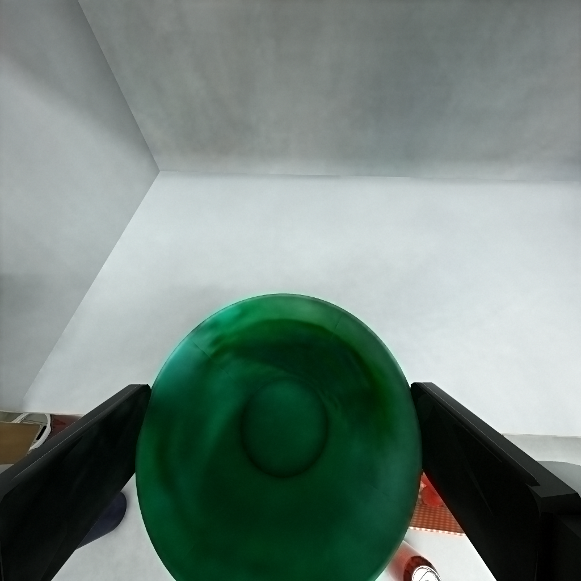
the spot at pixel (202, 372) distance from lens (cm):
9.4
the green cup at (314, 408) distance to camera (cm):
13.7
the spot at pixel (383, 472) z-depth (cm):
7.3
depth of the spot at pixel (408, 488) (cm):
6.1
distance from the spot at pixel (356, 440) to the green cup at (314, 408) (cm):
4.2
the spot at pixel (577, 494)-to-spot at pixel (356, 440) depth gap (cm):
6.4
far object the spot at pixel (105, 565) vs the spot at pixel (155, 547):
spot at pixel (105, 565)
